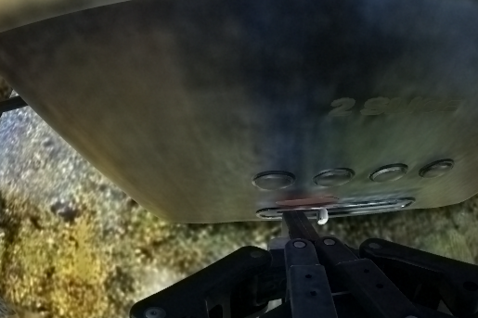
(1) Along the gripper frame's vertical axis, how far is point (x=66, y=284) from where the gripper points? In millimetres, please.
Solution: Go 65mm down.
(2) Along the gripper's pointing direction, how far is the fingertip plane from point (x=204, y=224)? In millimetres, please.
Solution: About 43mm, forward only.
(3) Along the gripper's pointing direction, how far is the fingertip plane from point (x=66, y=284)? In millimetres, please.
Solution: About 22mm, forward only.
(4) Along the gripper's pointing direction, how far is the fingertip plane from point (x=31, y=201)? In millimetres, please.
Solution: About 67mm, forward only.
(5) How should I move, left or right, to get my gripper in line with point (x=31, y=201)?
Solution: Point (x=31, y=201)? left.
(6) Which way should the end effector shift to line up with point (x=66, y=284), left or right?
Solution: For point (x=66, y=284), it's left.
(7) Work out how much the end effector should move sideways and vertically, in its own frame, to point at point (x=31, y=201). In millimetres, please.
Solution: Move 211mm left and 17mm down.
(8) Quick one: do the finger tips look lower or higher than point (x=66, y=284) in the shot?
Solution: In the shot, the finger tips appear higher than point (x=66, y=284).
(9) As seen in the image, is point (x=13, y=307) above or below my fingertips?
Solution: Point (x=13, y=307) appears below the fingertips in the image.
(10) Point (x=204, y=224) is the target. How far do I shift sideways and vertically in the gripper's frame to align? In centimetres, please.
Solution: It's 5.1cm left and 1.7cm down.
